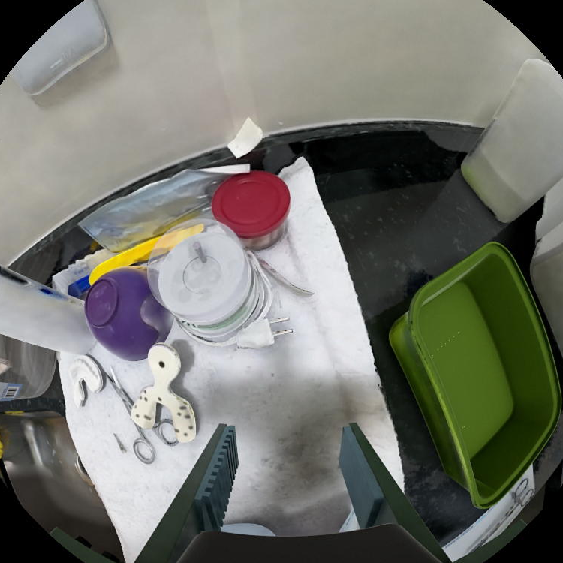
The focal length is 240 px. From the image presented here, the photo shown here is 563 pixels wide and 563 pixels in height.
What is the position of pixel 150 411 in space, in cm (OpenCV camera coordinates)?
(-12.7, 12.6, 18.3)

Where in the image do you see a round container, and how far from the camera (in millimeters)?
[263, 335], 211 millimeters

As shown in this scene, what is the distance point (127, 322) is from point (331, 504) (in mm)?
270

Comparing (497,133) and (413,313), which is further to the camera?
(497,133)

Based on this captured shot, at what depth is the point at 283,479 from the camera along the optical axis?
177mm

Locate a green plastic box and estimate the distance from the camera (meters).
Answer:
[461,329], 0.198 meters

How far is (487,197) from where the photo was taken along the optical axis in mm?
241

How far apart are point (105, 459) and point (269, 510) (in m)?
0.205

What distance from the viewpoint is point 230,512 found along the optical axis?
161 mm

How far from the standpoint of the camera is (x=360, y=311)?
0.210m

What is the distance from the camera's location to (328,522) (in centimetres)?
15.4

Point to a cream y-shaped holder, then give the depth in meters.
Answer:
(145, 402), 0.184 meters

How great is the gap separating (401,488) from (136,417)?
0.270 meters

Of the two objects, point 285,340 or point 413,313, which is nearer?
point 413,313

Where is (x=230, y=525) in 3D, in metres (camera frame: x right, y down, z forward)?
(-0.054, 0.253, 0.150)

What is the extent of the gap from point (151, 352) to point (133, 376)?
0.077m

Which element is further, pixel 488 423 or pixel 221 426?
pixel 488 423

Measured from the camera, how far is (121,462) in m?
0.177

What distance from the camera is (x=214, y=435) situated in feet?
0.264

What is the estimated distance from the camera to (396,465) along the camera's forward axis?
15.7 cm
